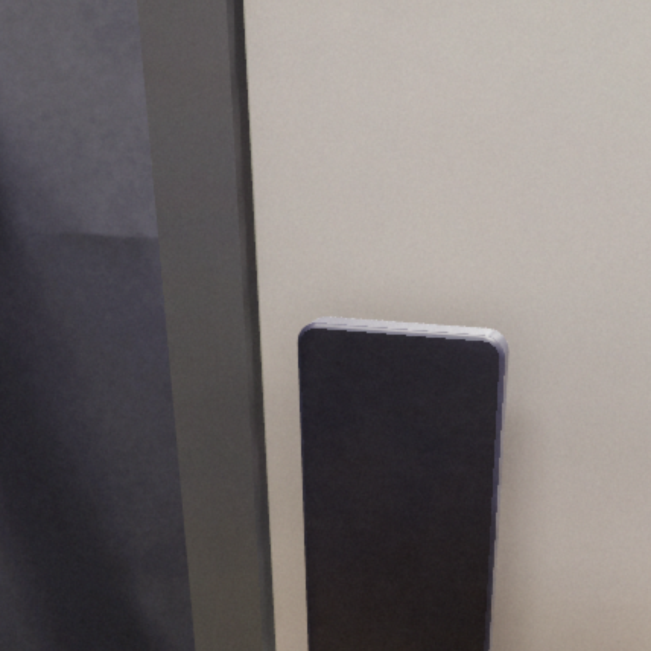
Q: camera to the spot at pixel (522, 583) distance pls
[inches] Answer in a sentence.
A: Seen from the camera, the spot at pixel (522, 583) lies at a depth of 6.2 inches.
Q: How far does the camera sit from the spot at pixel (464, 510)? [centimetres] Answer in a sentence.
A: In this image, the depth of the spot at pixel (464, 510) is roughly 12.2 centimetres.
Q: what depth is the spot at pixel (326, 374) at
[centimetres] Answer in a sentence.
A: Seen from the camera, the spot at pixel (326, 374) lies at a depth of 12.4 centimetres.
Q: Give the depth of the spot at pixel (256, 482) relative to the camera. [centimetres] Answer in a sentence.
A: The estimated depth of the spot at pixel (256, 482) from the camera is 17.3 centimetres.
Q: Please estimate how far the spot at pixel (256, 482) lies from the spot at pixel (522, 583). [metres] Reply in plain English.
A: Straight-line distance, the spot at pixel (256, 482) to the spot at pixel (522, 583): 0.057 metres.
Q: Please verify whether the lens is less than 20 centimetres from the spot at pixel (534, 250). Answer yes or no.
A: yes
